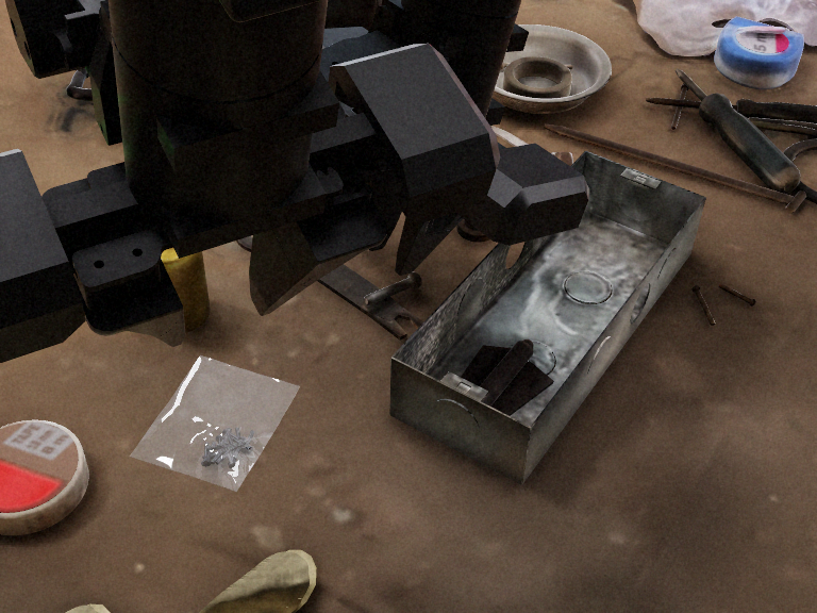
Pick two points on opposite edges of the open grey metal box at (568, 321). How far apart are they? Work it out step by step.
True size ≈ 9.1 cm
Opposite edges: (483, 258), (616, 356)
Size in pixels = √((616 - 483)² + (356 - 258)²) = 165 px
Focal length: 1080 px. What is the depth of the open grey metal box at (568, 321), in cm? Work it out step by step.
Depth = focal length · true size / size in pixels = 1080 · 9.1 / 165 = 59.6 cm
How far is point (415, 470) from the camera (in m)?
0.545
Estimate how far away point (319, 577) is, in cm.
50.0
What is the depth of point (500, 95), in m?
0.764
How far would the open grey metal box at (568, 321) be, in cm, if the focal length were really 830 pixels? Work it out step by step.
Depth = focal length · true size / size in pixels = 830 · 9.1 / 165 = 45.8 cm
